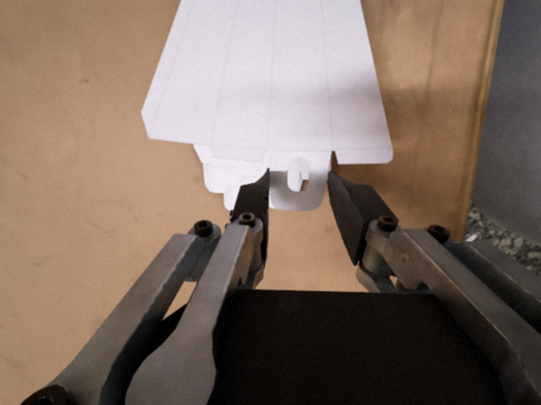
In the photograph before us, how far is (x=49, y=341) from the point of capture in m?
0.312

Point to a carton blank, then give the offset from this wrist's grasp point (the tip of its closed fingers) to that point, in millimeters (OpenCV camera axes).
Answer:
[216,60], offset (-48, -69, 2)

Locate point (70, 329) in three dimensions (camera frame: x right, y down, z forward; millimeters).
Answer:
(-272, 173, 306)

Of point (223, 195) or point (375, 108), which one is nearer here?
point (375, 108)

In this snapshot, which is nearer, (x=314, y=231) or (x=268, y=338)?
(x=268, y=338)

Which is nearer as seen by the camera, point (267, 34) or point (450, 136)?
point (267, 34)

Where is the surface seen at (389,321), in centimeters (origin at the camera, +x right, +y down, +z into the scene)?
(2.3, 2.3, 4.3)

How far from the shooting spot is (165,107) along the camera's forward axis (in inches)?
5.06

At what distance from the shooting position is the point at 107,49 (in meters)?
0.212

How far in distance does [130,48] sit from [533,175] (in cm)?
42.5

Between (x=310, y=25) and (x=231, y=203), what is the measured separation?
6.55 inches

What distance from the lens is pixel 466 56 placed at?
0.197m

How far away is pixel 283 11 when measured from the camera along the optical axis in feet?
0.470

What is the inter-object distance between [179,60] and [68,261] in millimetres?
287

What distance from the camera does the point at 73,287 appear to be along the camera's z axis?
11.30 inches

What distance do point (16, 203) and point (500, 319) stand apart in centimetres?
39.4

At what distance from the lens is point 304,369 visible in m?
0.036

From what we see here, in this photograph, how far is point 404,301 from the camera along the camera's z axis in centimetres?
4.7
